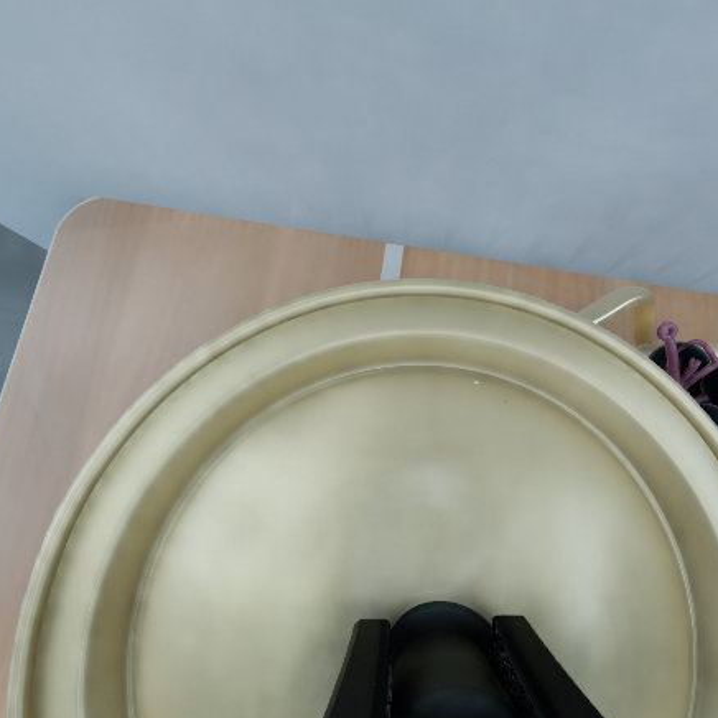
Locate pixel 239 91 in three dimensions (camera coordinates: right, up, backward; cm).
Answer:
(-4.6, 10.6, -17.1)

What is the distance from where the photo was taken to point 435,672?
5.9 centimetres

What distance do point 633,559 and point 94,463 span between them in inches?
4.74

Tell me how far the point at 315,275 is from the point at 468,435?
18.5 cm

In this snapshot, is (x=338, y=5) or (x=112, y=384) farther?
(x=112, y=384)

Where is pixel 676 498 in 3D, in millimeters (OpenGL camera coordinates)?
(77, -34, -86)

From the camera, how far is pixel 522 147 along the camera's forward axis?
0.535 ft

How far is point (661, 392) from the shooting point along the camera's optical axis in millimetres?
87

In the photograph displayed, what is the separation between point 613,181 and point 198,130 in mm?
188

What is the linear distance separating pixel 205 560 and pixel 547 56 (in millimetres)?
174

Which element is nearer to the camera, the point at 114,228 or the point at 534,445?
the point at 534,445

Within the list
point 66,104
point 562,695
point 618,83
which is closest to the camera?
point 562,695

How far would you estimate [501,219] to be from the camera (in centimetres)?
20.8

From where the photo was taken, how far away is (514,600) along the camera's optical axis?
0.251ft

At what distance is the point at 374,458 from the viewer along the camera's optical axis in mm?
85

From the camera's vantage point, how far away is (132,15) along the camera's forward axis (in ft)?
0.496

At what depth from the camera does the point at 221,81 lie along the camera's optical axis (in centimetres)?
16.8

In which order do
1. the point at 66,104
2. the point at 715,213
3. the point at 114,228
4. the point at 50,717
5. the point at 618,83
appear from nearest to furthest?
the point at 50,717
the point at 618,83
the point at 715,213
the point at 66,104
the point at 114,228

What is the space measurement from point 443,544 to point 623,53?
15.3 cm

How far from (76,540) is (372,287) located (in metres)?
0.083

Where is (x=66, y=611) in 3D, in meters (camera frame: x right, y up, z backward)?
(-0.060, -0.053, -0.080)

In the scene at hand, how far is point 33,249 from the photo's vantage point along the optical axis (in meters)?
1.156

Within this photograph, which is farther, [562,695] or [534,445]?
[534,445]
